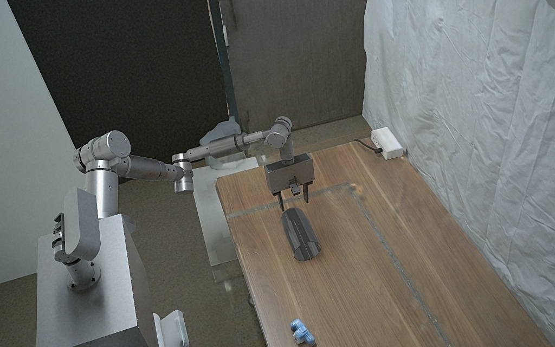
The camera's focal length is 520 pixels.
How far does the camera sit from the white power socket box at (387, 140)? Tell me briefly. Estimated at 6.6 ft.
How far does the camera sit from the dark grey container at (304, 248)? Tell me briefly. Estimated at 5.7 ft.
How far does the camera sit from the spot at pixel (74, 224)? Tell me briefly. Estimated at 3.0 ft.
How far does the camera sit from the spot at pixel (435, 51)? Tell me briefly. Estimated at 5.2 ft.
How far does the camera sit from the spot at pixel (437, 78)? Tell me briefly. Estimated at 5.3 ft.
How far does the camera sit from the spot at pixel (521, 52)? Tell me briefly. Estimated at 4.1 ft.
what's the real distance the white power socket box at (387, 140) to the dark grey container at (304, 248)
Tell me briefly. Somewhere around 1.9 ft.
